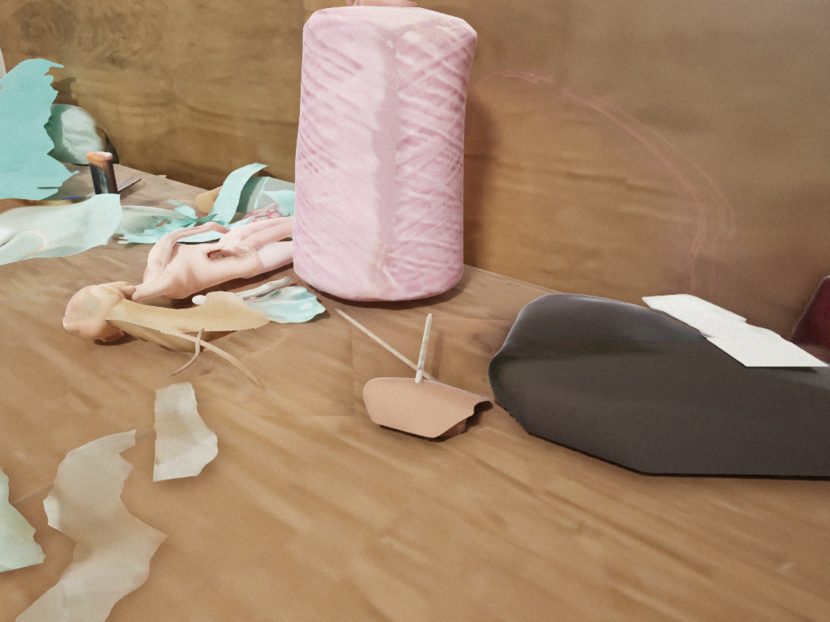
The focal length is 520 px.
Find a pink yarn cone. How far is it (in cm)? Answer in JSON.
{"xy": [391, 131], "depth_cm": 29.9}
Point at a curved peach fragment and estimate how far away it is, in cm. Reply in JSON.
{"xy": [446, 411], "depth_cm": 23.2}
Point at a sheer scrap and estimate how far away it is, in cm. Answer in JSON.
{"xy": [99, 518], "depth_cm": 18.4}
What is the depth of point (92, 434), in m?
0.225
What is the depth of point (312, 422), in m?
0.243
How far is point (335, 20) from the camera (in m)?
0.286
